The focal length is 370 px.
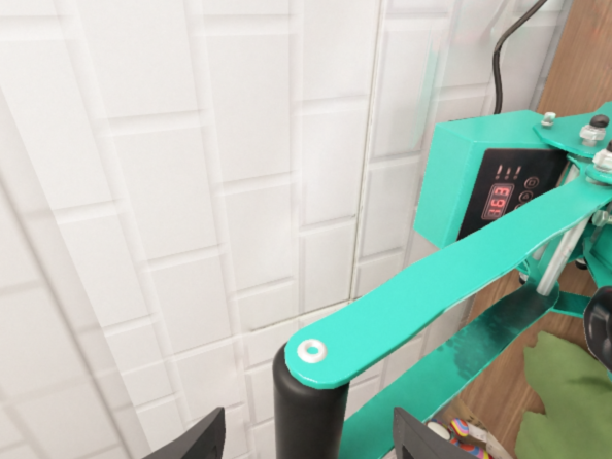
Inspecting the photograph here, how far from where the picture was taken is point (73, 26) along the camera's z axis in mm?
285

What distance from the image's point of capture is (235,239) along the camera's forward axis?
440 mm

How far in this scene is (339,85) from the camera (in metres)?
0.397

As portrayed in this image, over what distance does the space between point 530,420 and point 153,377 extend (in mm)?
578

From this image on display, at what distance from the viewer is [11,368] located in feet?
1.369

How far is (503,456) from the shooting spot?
74.6cm

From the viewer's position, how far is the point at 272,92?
0.371 meters

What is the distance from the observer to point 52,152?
1.048 ft

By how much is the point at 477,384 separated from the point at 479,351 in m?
0.555

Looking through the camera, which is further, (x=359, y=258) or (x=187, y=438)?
(x=359, y=258)

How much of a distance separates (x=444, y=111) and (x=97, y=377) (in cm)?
55.3

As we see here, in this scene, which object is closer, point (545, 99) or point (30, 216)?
point (30, 216)

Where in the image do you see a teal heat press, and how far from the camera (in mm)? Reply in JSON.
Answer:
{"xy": [521, 178], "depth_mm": 303}

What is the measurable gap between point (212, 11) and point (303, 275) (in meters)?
0.327

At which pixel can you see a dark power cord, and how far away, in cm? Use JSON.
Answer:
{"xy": [510, 31], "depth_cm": 38.6}

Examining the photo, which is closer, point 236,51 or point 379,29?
point 236,51

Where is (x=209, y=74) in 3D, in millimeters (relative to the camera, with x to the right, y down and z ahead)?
(-87, -141, 340)

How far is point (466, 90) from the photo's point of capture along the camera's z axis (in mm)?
470

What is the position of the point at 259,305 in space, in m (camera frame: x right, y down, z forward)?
(-0.064, 0.104, 0.510)
